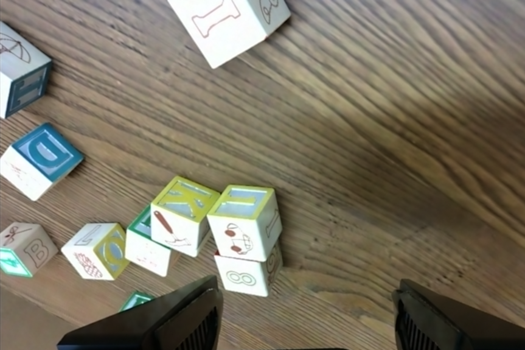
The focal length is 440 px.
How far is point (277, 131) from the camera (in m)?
0.227
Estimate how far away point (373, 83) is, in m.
0.196
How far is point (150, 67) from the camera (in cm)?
22.4
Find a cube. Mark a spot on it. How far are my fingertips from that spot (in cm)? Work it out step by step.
Where the fingertips would meet: at (307, 292), depth ≈ 18.3 cm
Cube: at (237, 274), depth ≈ 26.5 cm
Ahead = object depth − fingertip depth = 26.5 − 18.3 = 8.2 cm
Right of the fingertips ≈ -4.3 cm
Down from the fingertips ≈ 0.0 cm
Distance = √(ahead² + right² + down²) = √(8.2² + (-4.3)² + 0.0²) = 9.3 cm
